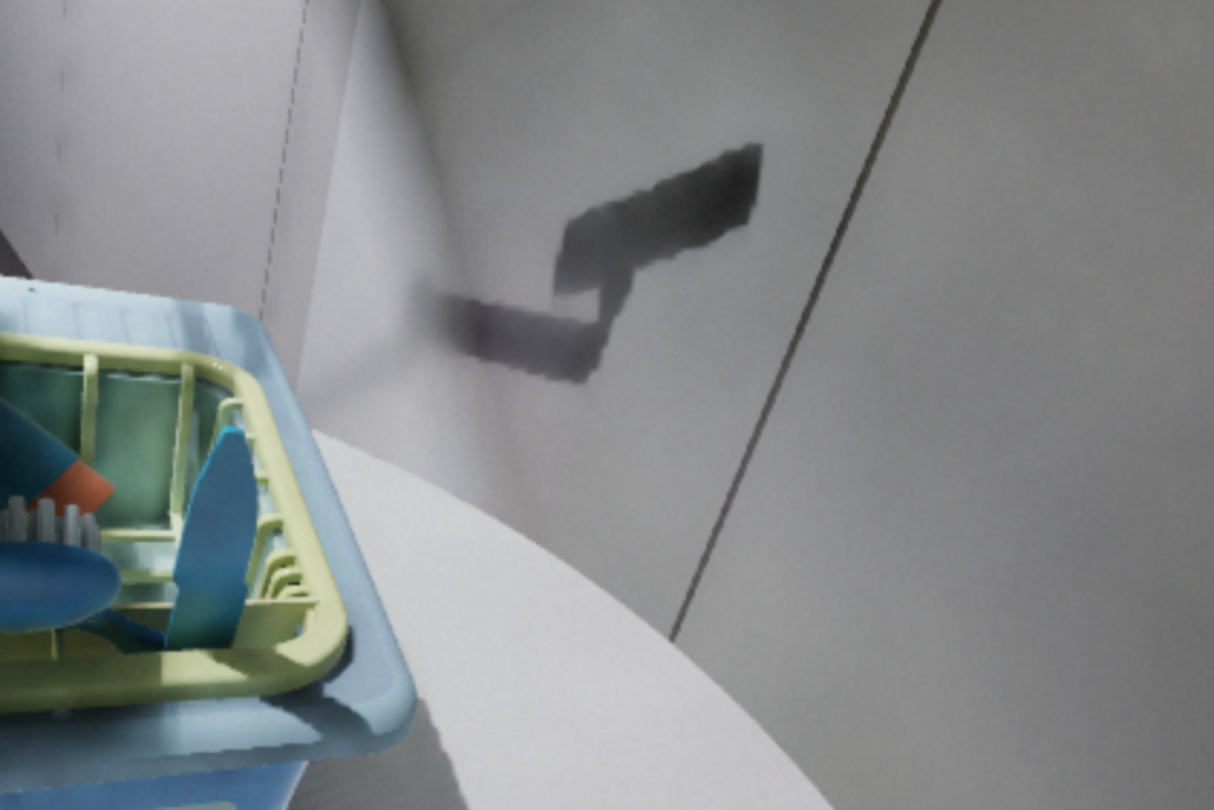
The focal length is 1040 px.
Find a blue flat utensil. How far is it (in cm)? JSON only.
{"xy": [226, 514], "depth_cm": 24.0}
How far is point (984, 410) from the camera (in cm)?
74.3
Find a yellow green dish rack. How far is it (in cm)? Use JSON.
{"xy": [266, 652], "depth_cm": 26.9}
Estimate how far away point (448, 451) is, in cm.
139.3
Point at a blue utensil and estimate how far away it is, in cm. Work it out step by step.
Pixel: (18, 583)
Edge pixels: (48, 630), (70, 504)
Span in pixels = √((70 - 48)² + (630 - 504)²) = 128 px
True span ≈ 3.0 cm
Distance from the camera = focal length · true span / span in pixels = 1040 · 3.0 / 128 = 24.4 cm
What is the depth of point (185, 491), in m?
0.405
